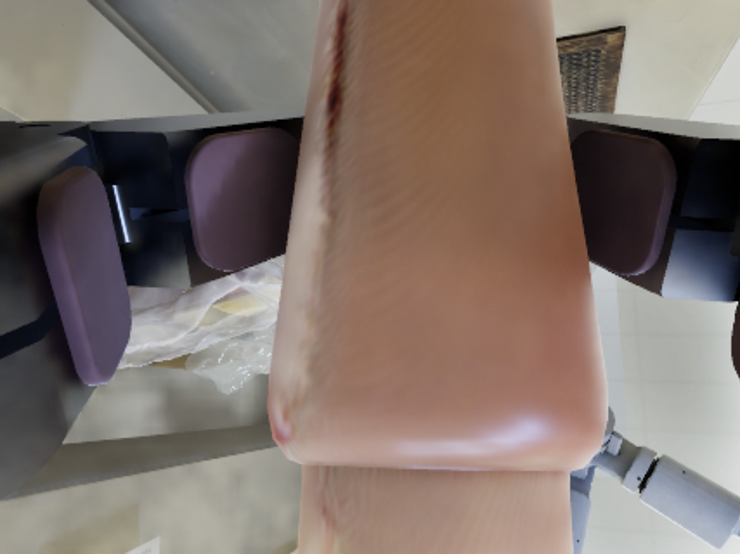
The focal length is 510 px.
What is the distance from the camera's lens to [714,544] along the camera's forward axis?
78.4 cm

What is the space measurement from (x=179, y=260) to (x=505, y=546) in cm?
8.2

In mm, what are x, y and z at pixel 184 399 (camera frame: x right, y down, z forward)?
(-353, 233, 981)

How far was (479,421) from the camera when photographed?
2.93 inches

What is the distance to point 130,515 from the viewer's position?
354 mm

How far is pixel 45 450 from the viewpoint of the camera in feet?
0.21

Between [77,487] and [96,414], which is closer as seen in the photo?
[77,487]

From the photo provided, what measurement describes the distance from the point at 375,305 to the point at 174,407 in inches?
38.24

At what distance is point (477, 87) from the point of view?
97 mm

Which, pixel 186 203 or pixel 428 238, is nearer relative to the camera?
pixel 428 238

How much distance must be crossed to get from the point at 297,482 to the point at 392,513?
0.57 m

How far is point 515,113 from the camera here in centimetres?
9.7

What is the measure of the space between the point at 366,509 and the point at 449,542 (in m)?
0.01

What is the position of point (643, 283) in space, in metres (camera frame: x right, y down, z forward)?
(0.060, 0.001, 0.109)

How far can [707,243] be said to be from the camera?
0.10 metres

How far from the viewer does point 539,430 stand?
77 mm

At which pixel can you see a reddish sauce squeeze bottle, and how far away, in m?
[421,127], 0.093 m
